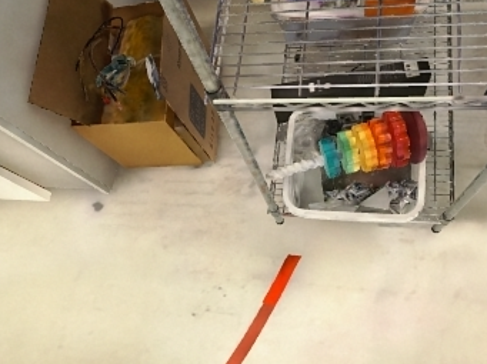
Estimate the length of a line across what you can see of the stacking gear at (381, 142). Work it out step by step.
True span ≈ 12.2 cm
Endpoints: (376, 118), (387, 166)
Apparent span = √((387 − 376)² + (166 − 118)²) = 49 px
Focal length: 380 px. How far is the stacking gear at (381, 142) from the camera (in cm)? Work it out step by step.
Distance = focal length × true span / apparent span = 380 × 12.2 / 49 = 94.6 cm
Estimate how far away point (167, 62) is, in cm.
103.4
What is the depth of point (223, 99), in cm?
61.0
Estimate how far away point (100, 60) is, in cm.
118.7
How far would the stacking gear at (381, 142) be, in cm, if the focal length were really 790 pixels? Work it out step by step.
Distance = focal length × true span / apparent span = 790 × 12.2 / 49 = 196.7 cm
